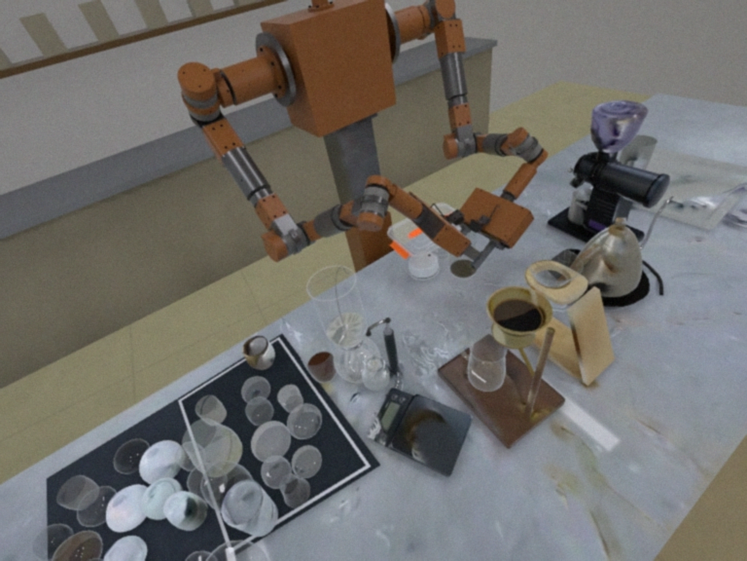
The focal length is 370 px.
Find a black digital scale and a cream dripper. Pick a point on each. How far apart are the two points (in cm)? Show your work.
Black digital scale: at (410, 435), depth ~ 74.1 cm
Cream dripper: at (507, 340), depth ~ 71.2 cm
Difference across the image ~ 26.9 cm
Depth difference = 74.1 - 71.2 = 2.9 cm
Distance = sqrt(difference across the image**2 + depth difference**2) = sqrt(26.9**2 + 2.9**2) = 27.1 cm
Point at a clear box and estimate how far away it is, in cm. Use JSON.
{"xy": [437, 258], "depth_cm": 103.4}
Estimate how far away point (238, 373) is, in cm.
95.1
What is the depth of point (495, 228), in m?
0.857
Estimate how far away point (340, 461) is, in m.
0.748
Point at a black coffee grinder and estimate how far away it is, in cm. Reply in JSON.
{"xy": [633, 186], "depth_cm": 92.4}
